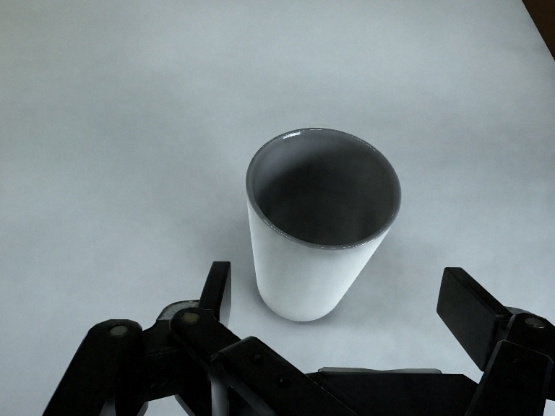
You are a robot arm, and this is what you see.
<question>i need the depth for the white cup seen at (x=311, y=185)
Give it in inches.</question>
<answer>The depth is 10 in.</answer>
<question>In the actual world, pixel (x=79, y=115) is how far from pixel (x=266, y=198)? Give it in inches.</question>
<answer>That's roughly 11 in.</answer>
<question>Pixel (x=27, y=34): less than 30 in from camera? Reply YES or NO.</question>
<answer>YES</answer>
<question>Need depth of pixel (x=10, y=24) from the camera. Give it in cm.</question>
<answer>Close to 50 cm.</answer>
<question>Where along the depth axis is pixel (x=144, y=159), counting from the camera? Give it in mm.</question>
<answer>Pixel (x=144, y=159) sits about 378 mm away.</answer>
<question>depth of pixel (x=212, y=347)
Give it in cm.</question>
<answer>About 10 cm from the camera.</answer>
